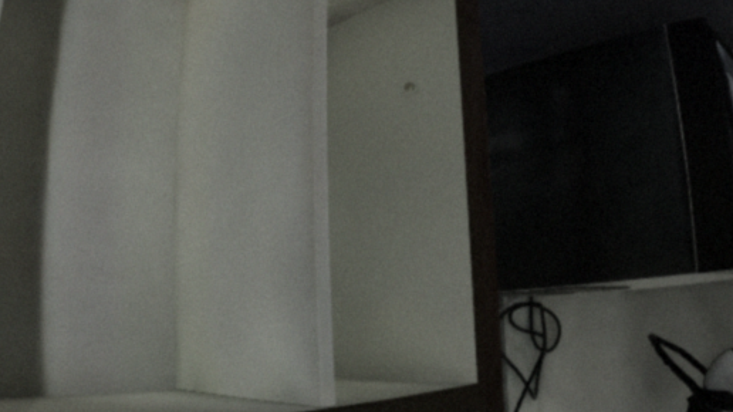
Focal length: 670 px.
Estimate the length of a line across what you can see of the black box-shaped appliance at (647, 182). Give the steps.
Actual size ≈ 38.5 cm
Endpoints: (631, 32), (659, 286)
Size in pixels = √((659 - 631)² + (286 - 32)²) = 256 px
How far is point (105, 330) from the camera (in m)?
0.751
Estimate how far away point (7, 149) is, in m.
0.676
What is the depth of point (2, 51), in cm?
67.6
